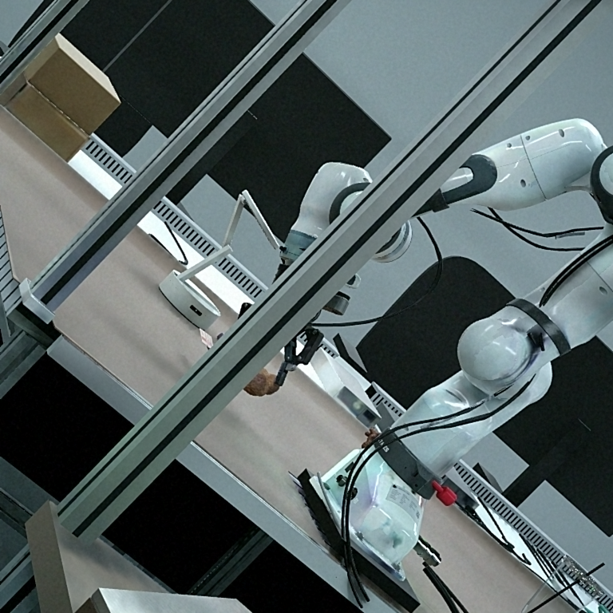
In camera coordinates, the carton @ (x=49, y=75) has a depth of 3.70 meters.
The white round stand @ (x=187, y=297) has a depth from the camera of 3.40 meters.
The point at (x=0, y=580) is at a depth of 2.02 meters.
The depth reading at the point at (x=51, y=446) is 3.97 meters.
